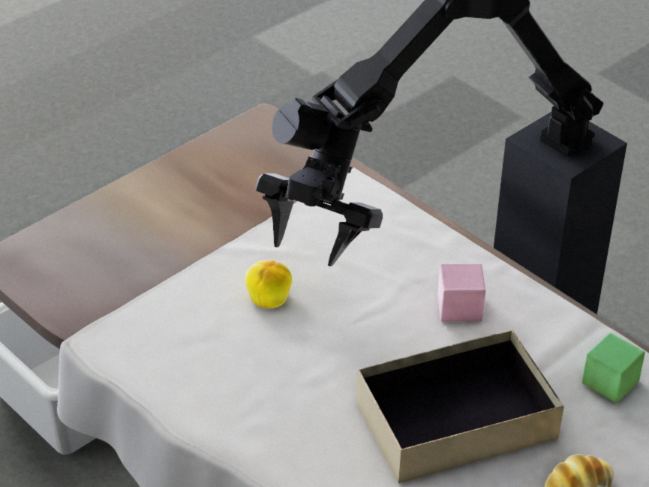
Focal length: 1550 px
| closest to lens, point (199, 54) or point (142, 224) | Point (142, 224). |
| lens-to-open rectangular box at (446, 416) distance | 2.14 metres. |
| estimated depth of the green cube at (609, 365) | 2.14 metres. |
